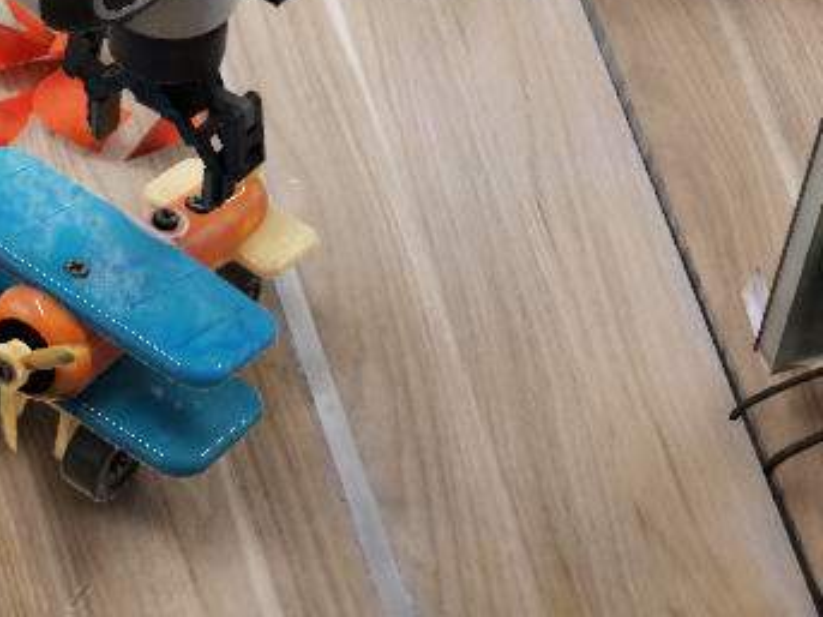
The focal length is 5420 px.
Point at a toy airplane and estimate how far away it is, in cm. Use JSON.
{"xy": [44, 310], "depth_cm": 342.1}
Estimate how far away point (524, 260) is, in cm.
365.4
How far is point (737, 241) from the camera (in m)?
3.72
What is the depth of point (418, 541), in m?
3.49
